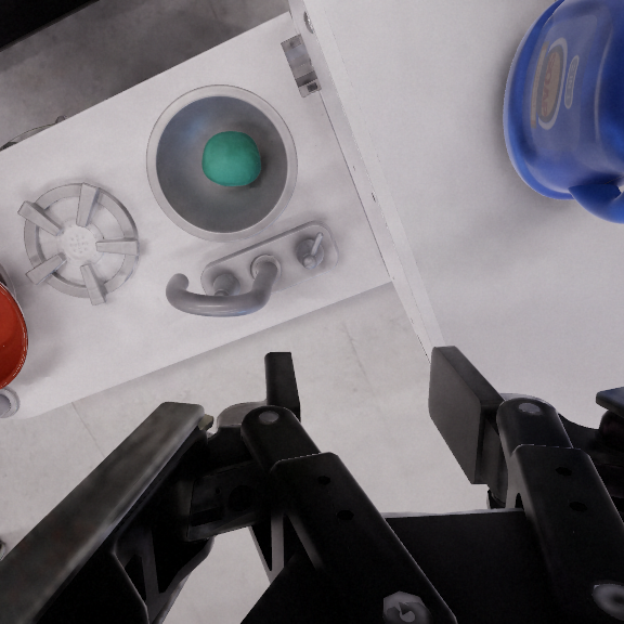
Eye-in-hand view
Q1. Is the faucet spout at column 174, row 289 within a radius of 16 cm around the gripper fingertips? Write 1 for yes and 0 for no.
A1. 0

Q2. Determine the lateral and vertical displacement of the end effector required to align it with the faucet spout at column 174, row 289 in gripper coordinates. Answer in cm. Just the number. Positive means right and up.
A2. (-9.9, -8.0)

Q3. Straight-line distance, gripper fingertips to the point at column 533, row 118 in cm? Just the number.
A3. 12.1

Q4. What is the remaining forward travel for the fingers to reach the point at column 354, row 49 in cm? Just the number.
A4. 11.0

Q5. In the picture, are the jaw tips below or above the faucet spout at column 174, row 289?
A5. below

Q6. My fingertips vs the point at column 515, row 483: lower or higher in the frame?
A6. higher

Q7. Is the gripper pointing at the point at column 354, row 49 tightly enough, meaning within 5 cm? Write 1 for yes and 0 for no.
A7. 0

